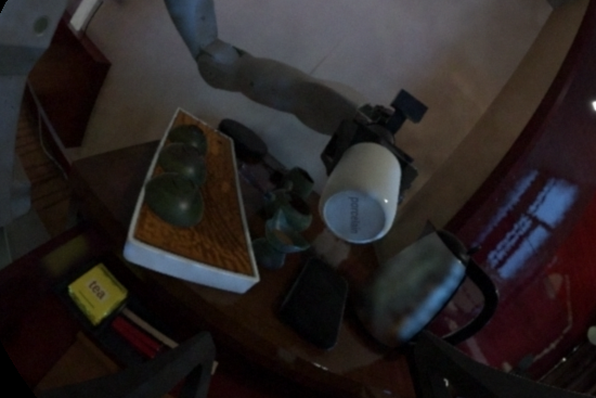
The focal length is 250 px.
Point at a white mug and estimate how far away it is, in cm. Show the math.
Location: (351, 216)
Endpoints: (328, 181), (396, 203)
Size in the image = √((396 − 328)² + (203 − 181)²) = 71 px
Real size ≈ 6.6 cm
Distance = focal length × real size / size in the image = 250 × 6.6 / 71 = 23.2 cm
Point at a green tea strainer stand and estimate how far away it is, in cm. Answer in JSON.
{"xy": [279, 229], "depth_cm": 36.3}
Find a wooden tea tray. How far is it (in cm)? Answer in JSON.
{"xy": [214, 254], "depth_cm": 24.4}
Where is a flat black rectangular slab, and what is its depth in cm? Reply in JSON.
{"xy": [309, 295], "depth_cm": 31.6}
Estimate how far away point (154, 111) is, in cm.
77.2
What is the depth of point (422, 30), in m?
0.67
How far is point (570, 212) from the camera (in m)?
0.48
